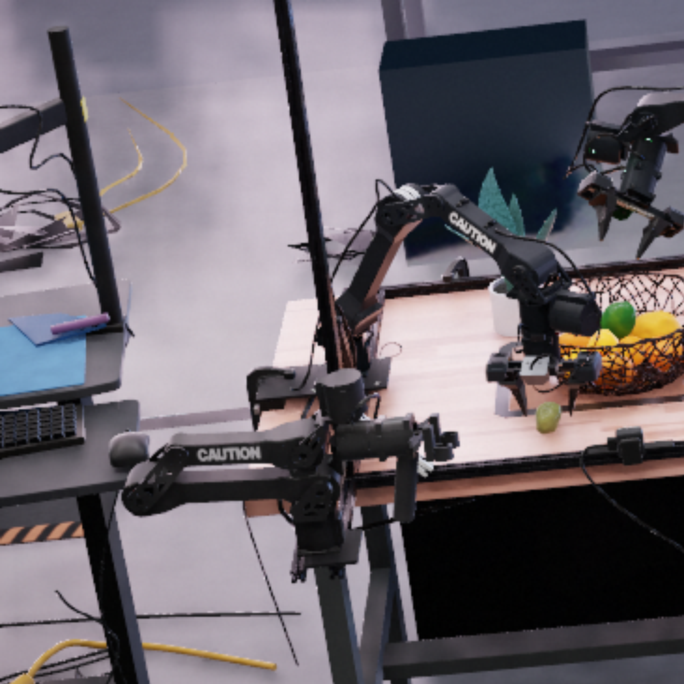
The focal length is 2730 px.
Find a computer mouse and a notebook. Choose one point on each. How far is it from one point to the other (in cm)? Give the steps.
Computer mouse: pixel (120, 455), depth ≈ 414.7 cm
Notebook: pixel (34, 326), depth ≈ 459.7 cm
Offset in the image plane ≈ 28.6 cm
Depth offset = 459.7 − 414.7 = 45.0 cm
Total distance = √(offset in the image plane² + depth offset²) = √(28.6² + 45.0²) = 53.3 cm
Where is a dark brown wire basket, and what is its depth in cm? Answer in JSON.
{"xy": [647, 365], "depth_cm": 433.2}
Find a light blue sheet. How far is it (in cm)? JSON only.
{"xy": [55, 361], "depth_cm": 446.6}
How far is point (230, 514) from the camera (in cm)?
606.4
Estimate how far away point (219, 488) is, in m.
3.947
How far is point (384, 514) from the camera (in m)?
5.008
